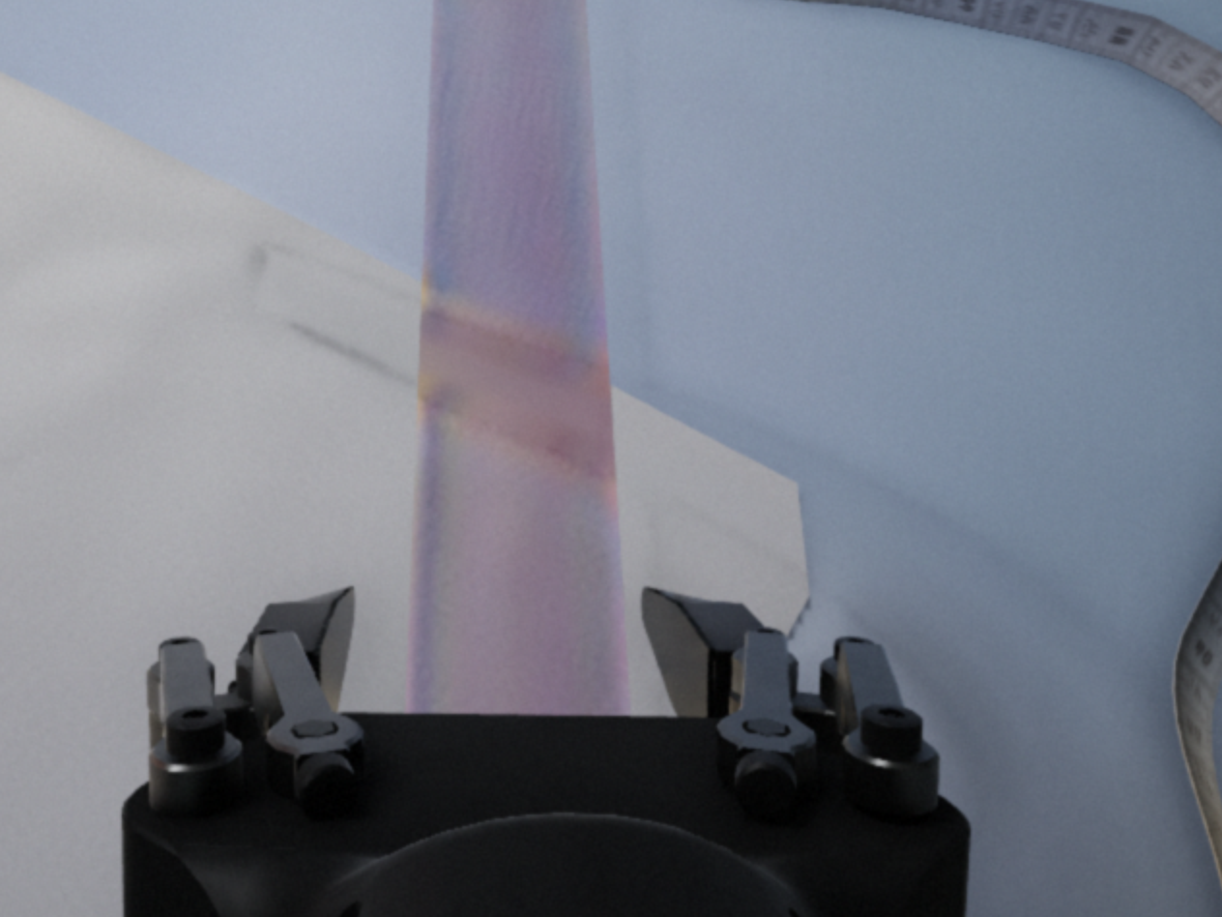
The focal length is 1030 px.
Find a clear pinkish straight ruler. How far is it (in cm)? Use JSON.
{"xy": [499, 134], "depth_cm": 32.2}
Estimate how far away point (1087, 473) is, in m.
0.27
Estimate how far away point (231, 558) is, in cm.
25.7
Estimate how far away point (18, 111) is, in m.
0.33
